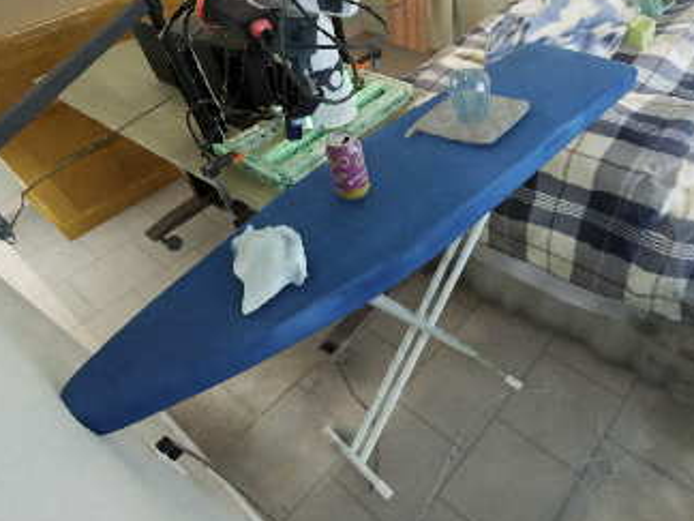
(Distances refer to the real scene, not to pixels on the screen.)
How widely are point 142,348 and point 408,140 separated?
641 millimetres

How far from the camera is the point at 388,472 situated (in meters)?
1.40

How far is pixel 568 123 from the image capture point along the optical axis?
0.93 meters

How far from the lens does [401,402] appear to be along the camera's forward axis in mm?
1544

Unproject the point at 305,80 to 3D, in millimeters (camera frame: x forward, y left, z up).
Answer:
(649, 44, 242)

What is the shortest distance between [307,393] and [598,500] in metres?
0.99

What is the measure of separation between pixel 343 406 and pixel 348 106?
97.6 cm

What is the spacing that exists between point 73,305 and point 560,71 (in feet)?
6.91

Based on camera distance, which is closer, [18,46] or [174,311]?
[174,311]

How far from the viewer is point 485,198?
826 millimetres

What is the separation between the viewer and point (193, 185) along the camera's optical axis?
2225mm

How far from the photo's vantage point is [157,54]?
1.51 metres

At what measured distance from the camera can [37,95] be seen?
2.795ft

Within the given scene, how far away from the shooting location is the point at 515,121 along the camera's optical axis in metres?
0.95

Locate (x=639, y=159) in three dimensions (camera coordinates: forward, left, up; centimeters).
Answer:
(107.9, -77.5, 26.5)

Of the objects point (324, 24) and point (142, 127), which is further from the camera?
point (142, 127)

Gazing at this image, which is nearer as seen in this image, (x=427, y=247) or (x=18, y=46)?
(x=427, y=247)
